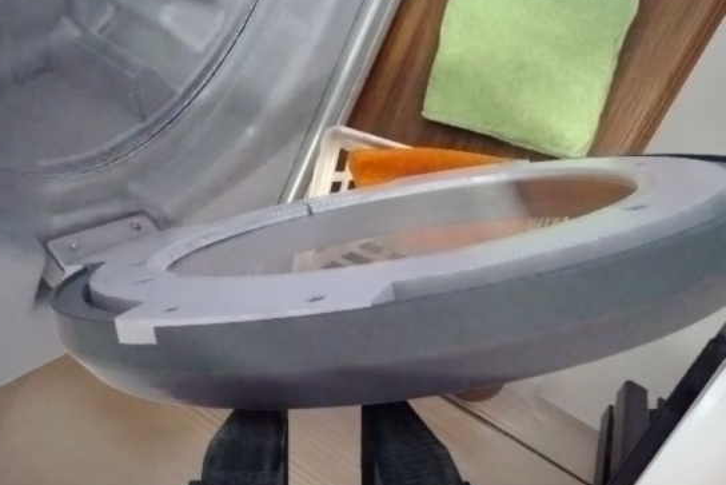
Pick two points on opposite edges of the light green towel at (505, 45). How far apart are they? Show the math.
Real size ≈ 10.4 cm
Edges: (441, 26), (612, 77)
Size in the image = √((612 − 441)² + (77 − 26)²) = 178 px
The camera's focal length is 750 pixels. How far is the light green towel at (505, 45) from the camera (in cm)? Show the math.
Depth = focal length × real size ÷ size in the image = 750 × 10.4 ÷ 178 = 43.8 cm
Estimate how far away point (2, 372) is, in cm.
30.5
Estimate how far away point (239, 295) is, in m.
0.185
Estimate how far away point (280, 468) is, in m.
0.156
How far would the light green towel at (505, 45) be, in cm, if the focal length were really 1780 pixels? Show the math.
Depth = focal length × real size ÷ size in the image = 1780 × 10.4 ÷ 178 = 104.0 cm
